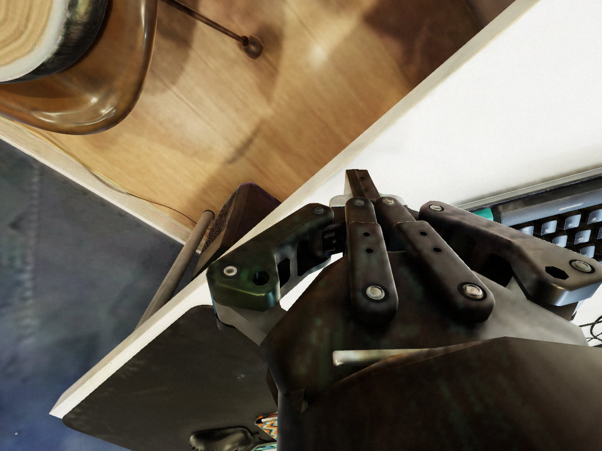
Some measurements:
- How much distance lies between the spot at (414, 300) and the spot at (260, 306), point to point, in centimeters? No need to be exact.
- 4 cm
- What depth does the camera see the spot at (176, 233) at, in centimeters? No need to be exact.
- 111 cm
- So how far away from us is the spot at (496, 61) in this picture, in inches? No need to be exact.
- 9 in
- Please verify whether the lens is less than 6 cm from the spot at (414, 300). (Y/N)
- N
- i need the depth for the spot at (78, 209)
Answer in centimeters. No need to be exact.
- 93 cm
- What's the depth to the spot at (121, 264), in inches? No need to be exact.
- 36 in
